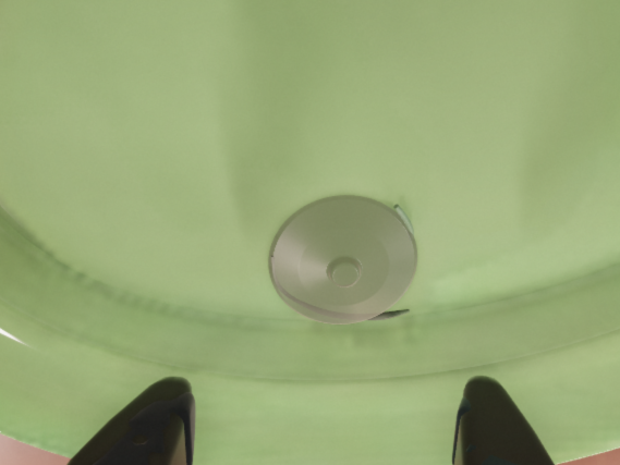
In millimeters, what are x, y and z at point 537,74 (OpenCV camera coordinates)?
(38, -27, 161)

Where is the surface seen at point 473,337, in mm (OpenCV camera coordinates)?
(31, 20, 181)

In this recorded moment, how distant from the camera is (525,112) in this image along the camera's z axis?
0.537ft

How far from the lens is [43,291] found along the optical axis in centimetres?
17.0

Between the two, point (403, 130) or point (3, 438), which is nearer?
point (403, 130)

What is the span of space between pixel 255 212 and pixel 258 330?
2.5 centimetres

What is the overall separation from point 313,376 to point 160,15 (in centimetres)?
7.2

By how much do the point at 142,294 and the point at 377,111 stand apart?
5.6 centimetres

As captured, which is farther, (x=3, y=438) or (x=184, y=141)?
(x=3, y=438)

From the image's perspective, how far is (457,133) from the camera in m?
0.17

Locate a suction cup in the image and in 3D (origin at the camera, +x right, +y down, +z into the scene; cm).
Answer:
[327,241], at (0.3, 0.2, 17.0)

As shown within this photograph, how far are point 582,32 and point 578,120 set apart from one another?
0.02 m

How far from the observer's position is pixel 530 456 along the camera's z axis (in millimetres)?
129

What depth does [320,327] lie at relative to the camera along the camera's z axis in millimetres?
182

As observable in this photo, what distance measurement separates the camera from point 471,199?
0.561ft

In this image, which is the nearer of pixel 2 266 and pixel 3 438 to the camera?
pixel 2 266

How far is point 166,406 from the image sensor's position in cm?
13.8

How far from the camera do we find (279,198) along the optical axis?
16.9 cm
